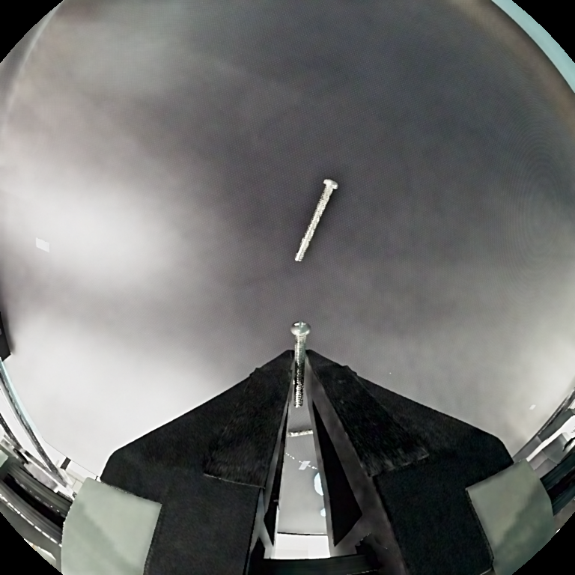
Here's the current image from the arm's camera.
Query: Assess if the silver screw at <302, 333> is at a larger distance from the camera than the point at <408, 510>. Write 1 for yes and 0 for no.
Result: 1
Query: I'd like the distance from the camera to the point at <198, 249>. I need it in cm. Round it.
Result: Roughly 13 cm
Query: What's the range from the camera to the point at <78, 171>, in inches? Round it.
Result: Roughly 4 in
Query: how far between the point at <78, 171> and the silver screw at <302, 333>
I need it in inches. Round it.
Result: Roughly 6 in
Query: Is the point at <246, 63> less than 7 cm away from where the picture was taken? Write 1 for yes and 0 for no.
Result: 0
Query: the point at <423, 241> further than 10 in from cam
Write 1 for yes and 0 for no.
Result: 0
